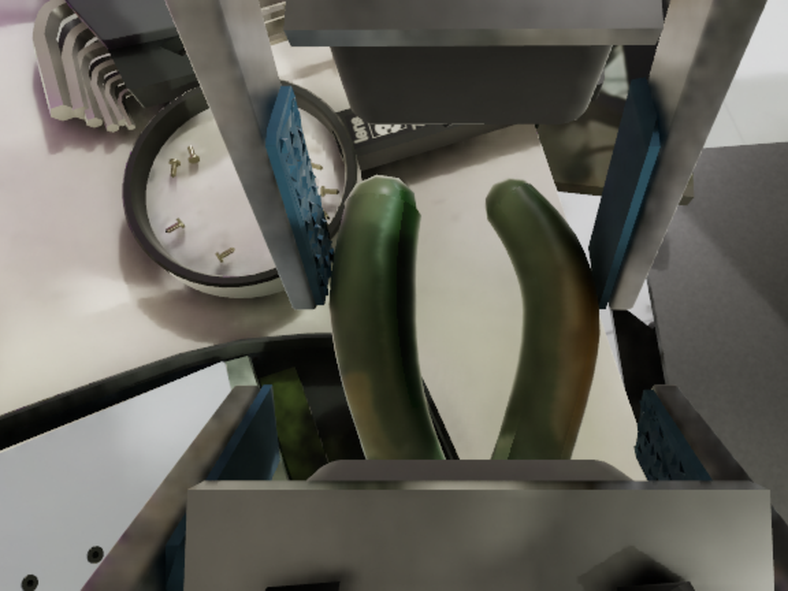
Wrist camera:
Right now, the spot at pixel x=2, y=40 is 25.9 centimeters from the gripper tips.
The spot at pixel x=323, y=59 lies to the gripper's left.
Counting only the direction the gripper points, the spot at pixel x=323, y=59 is ahead of the jaw tips by 14.7 centimeters.
